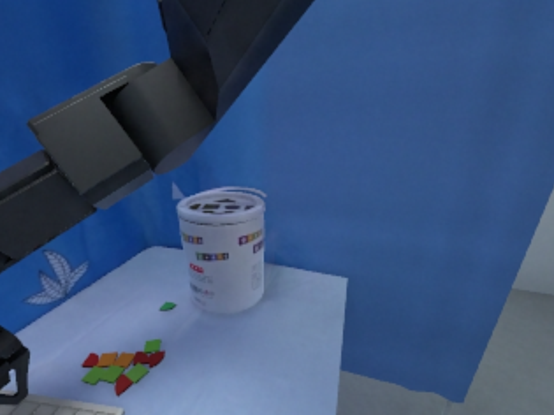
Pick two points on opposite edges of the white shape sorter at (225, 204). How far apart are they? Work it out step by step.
Real span ≈ 17.5 cm
Opposite edges: (177, 210), (263, 201)
Apparent span = √((263 - 177)² + (210 - 201)²) = 86 px
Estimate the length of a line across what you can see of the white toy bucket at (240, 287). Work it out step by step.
Real span ≈ 15.7 cm
Opposite edges: (186, 264), (263, 262)
Apparent span = √((263 - 186)² + (264 - 262)²) = 77 px
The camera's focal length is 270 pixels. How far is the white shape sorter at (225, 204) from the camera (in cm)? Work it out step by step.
Distance from the camera = focal length × real span / apparent span = 270 × 17.5 / 86 = 54.9 cm
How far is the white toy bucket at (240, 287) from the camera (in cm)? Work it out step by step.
Distance from the camera = focal length × real span / apparent span = 270 × 15.7 / 77 = 55.1 cm
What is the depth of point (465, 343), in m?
0.65
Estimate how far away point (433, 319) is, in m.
0.65
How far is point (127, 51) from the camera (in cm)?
66.7
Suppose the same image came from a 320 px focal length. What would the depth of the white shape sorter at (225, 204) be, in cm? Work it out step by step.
Distance from the camera = focal length × real span / apparent span = 320 × 17.5 / 86 = 65.1 cm
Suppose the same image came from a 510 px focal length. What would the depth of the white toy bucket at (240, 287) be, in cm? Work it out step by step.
Distance from the camera = focal length × real span / apparent span = 510 × 15.7 / 77 = 104.0 cm
